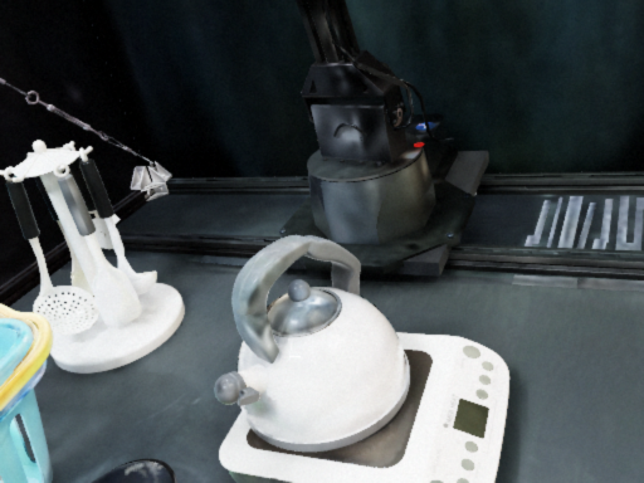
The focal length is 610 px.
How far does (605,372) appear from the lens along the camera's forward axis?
458mm

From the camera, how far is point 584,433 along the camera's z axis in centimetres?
41.5

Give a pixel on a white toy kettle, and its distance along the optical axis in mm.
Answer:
(344, 389), 388 mm

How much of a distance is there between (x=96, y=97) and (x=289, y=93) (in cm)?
28.7

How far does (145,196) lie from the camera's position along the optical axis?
0.953 meters

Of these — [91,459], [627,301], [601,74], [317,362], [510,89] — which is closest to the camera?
[317,362]

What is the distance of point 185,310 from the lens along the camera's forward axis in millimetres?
656

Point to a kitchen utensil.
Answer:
[122,306]

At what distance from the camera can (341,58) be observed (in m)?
0.582

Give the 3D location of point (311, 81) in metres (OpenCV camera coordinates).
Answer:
(-0.011, -0.160, 0.609)

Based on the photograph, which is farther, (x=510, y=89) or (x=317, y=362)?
(x=510, y=89)

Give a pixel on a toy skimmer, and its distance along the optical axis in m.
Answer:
(27, 216), 0.573 m

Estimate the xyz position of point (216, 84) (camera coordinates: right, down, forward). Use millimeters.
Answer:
(-148, -220, 862)

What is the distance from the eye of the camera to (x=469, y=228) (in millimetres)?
688

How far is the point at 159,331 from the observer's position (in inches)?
23.87

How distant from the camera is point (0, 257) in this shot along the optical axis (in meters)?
0.759

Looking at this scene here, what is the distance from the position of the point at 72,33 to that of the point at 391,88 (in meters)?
0.511

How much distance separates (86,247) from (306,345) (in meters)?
0.304

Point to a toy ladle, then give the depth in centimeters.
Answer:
(97, 195), 58.0 centimeters

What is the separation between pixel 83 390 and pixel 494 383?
371 mm

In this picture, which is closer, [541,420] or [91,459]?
[541,420]

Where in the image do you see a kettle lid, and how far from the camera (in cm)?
(310, 311), 40.2 cm
